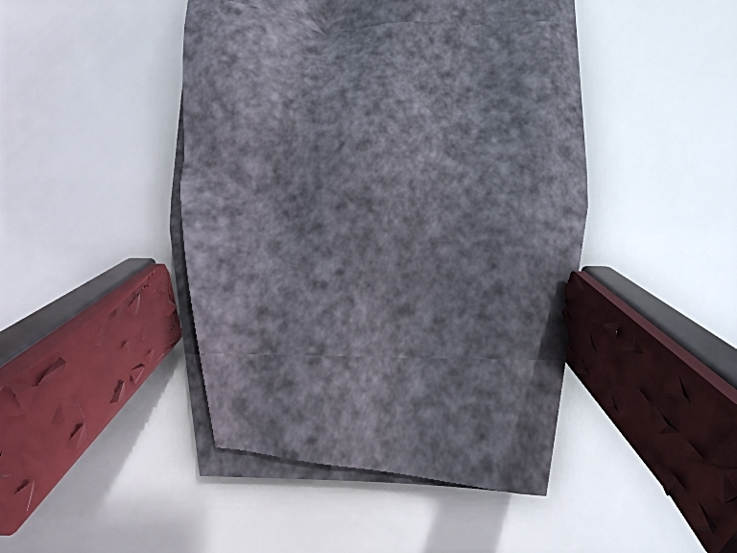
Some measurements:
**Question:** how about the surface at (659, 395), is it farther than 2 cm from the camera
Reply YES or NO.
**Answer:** YES

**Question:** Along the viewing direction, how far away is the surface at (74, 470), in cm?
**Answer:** I'd say 8.0 cm.

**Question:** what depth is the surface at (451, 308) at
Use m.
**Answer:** The surface at (451, 308) sits about 0.071 m away.

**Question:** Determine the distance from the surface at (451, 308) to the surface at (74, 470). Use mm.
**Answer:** Roughly 89 mm.

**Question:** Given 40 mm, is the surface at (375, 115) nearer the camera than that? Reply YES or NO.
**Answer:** NO

